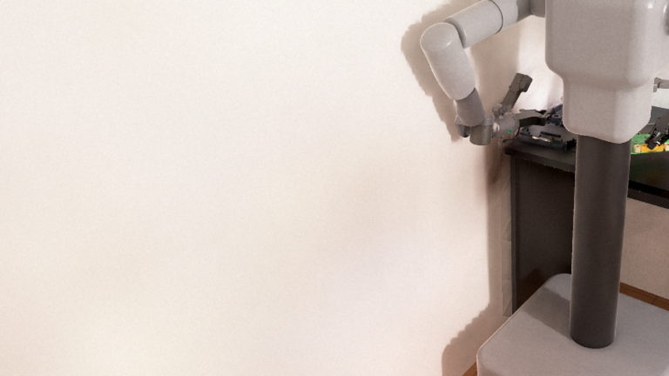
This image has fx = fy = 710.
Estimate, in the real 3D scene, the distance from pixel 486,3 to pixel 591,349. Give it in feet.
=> 3.5
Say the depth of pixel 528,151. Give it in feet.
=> 6.9
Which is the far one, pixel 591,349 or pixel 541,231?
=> pixel 541,231
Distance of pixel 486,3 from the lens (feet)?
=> 5.5
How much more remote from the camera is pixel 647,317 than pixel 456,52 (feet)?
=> 1.7
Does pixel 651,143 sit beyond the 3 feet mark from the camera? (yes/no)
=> yes
